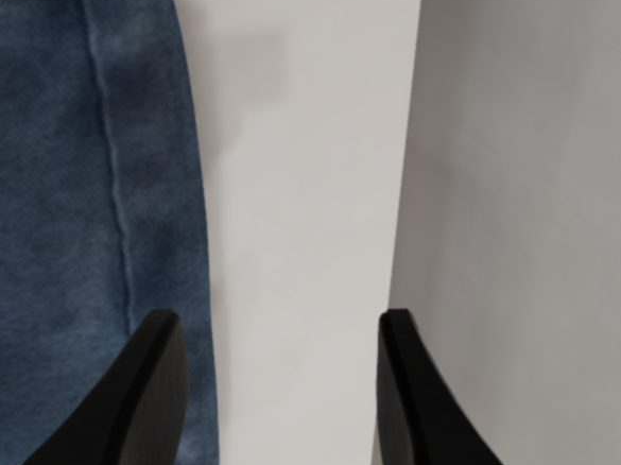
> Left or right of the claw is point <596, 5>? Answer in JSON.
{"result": "right"}
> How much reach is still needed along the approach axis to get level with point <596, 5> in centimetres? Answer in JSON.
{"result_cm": 12.8}
